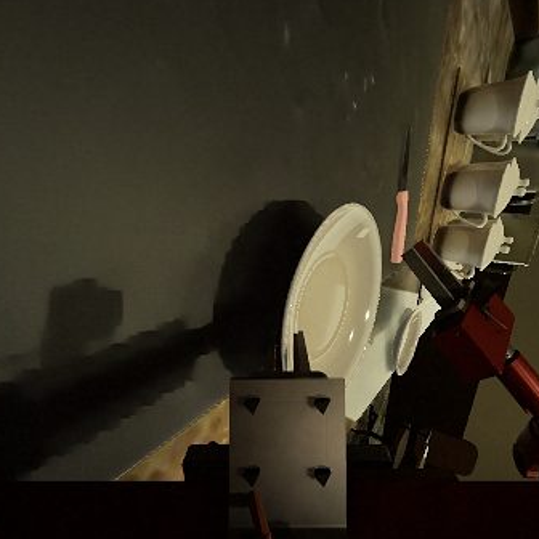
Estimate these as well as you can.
fingertip plane to the knife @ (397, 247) = 10.7 inches
the knife left or right of hand = Right
